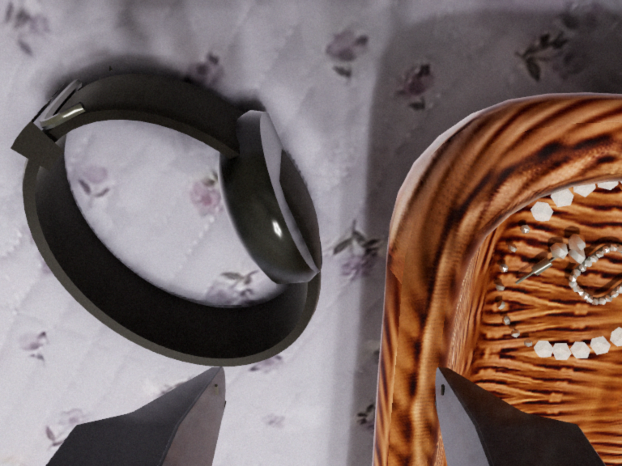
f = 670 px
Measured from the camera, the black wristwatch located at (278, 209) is 0.149 metres away.
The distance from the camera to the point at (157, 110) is 0.147 metres.
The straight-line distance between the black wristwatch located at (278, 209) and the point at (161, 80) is 0.043 metres.
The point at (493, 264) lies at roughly 0.187 metres from the camera.
